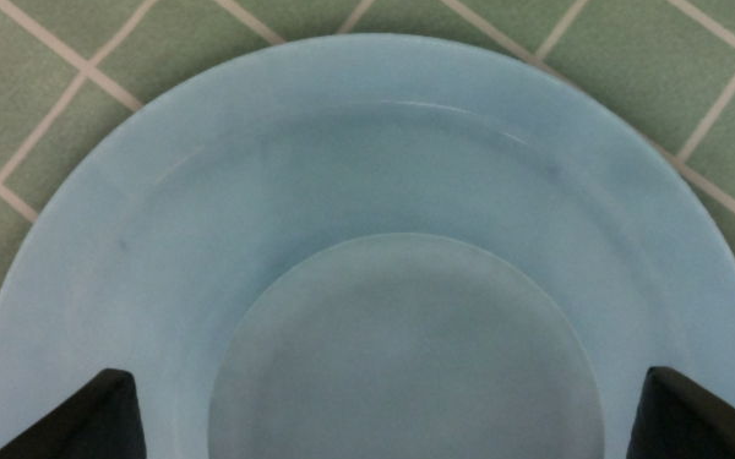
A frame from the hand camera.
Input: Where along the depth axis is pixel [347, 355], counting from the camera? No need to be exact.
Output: 10 centimetres
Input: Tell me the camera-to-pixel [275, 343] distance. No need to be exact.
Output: 10 centimetres
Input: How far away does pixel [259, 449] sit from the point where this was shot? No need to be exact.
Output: 10 centimetres
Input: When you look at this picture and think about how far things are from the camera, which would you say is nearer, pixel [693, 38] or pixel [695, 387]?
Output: Pixel [695, 387]
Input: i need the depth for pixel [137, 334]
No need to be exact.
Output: 18 centimetres
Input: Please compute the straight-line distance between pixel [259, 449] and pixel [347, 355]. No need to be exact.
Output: 2 centimetres
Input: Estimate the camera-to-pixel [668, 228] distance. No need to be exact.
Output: 18 centimetres
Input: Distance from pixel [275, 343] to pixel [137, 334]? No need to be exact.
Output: 9 centimetres
